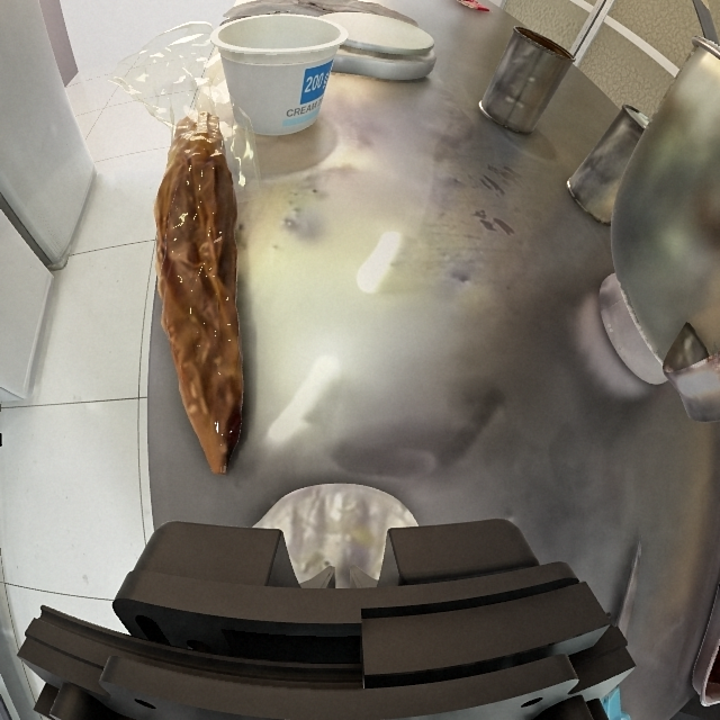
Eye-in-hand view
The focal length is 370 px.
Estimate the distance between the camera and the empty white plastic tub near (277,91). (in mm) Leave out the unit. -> 202
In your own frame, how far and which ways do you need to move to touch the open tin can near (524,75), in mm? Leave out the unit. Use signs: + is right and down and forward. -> [+172, -308, +206]
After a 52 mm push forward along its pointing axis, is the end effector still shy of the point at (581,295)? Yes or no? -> Yes.
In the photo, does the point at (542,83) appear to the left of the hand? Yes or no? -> No.
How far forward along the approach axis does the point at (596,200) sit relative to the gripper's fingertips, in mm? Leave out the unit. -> 176
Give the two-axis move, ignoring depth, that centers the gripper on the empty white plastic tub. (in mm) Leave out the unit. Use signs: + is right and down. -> [-42, -244]
